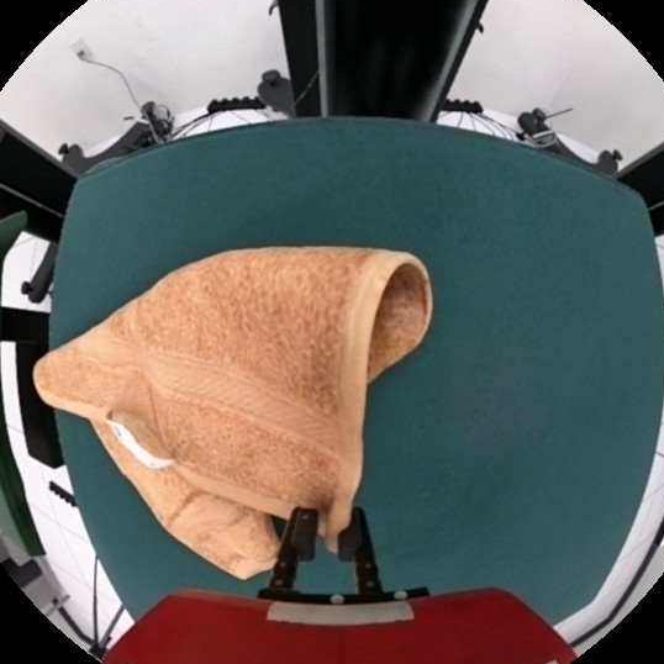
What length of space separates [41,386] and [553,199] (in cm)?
52.1

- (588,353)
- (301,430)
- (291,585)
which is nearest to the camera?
(291,585)

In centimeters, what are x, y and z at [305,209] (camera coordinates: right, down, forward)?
(-2.0, -9.0, 19.4)

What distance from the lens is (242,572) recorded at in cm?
17.8

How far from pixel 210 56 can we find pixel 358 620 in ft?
4.665

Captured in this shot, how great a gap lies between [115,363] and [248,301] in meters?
0.138

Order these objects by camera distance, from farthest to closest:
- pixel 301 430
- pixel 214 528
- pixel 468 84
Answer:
pixel 468 84
pixel 214 528
pixel 301 430

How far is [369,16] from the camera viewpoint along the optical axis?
168 mm

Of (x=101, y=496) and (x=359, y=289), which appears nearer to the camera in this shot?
(x=359, y=289)

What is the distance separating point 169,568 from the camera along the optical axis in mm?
183

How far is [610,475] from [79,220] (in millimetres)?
654

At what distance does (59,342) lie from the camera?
0.635 ft

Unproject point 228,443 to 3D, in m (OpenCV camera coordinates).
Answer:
(-0.054, 0.059, 0.134)

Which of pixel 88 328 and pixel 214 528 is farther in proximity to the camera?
pixel 88 328

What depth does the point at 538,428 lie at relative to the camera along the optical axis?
0.606 ft

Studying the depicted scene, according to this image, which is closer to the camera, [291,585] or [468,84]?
[291,585]

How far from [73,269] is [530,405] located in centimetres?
44.1

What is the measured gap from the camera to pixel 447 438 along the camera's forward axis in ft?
0.611

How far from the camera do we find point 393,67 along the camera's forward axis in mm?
241

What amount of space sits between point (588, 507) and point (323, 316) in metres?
0.367

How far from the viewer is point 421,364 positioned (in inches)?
7.43

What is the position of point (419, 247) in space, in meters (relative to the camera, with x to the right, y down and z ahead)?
(0.063, -0.061, 0.192)

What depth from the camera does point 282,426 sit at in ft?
0.409
